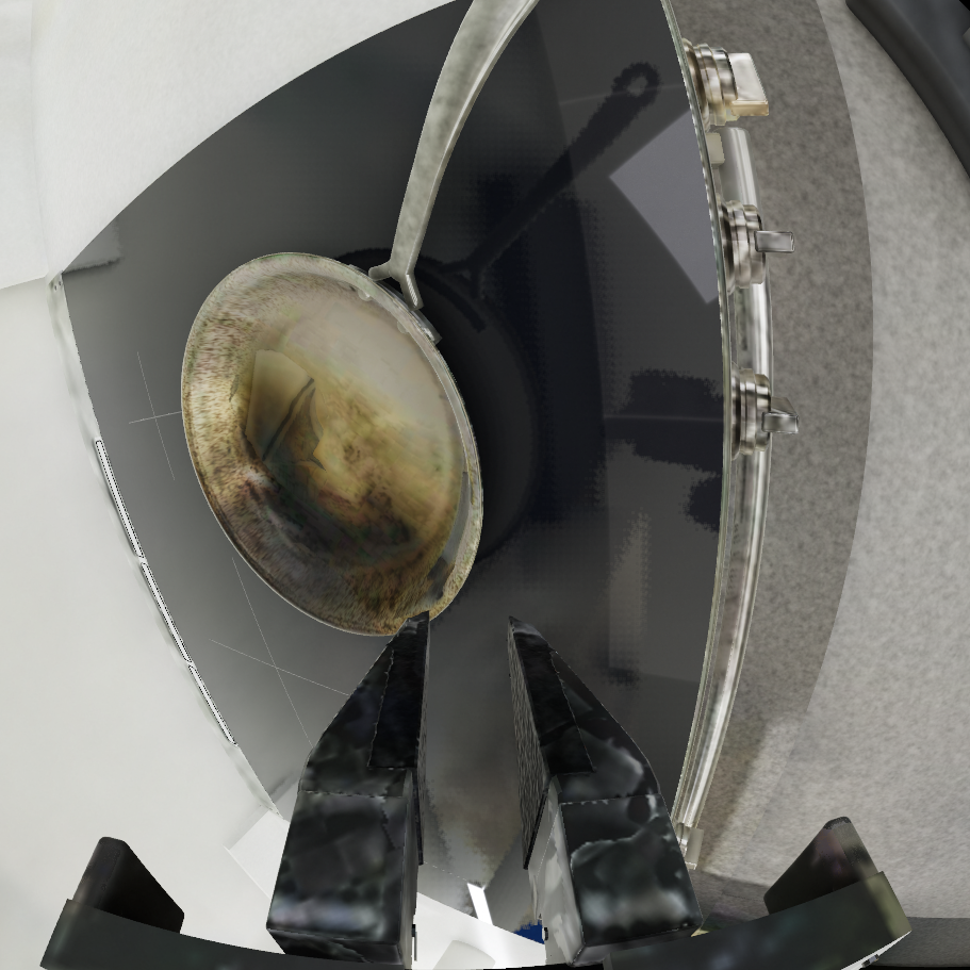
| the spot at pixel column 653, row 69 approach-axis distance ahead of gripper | 2.2 in. |
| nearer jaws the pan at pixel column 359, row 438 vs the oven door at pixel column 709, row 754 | The pan. |
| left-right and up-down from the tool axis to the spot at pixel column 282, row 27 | 3.6 in left and 10.3 in up. |
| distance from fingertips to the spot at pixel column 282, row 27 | 12.4 in. |
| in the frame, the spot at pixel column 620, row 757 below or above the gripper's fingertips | Below. |
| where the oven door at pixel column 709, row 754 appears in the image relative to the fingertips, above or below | Below. |
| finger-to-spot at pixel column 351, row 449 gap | 6.1 in. |
